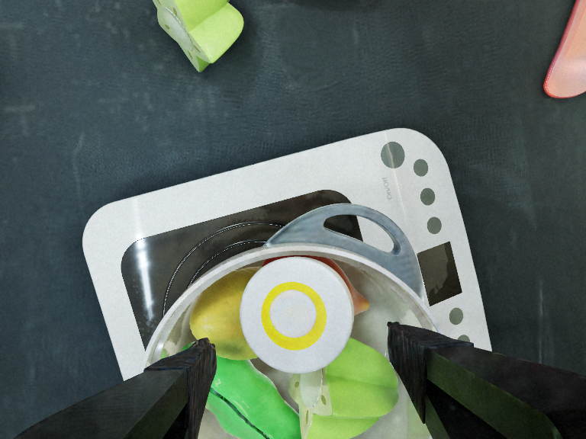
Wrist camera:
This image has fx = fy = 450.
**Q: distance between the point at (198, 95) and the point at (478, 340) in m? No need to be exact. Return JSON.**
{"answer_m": 0.19}

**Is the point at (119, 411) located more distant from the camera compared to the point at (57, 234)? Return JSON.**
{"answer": false}

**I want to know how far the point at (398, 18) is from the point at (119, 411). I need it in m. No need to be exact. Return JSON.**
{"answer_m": 0.23}

